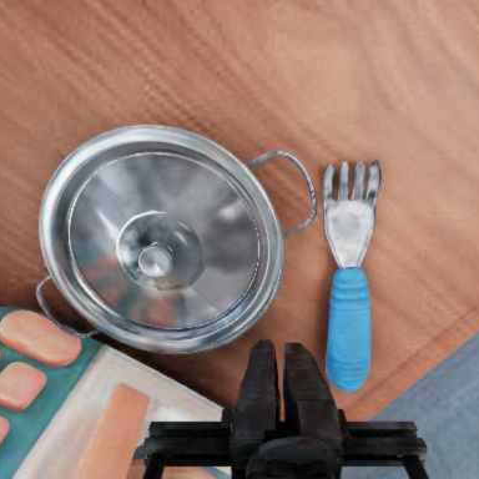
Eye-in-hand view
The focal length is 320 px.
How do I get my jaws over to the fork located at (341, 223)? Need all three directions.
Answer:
About 3.1 centimetres right, 6.4 centimetres up and 2.3 centimetres forward.
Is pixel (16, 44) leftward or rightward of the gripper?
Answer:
I'd say left.
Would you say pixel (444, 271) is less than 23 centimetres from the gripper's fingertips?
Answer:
Yes.
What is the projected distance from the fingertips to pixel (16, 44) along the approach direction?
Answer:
2.4 centimetres or so.
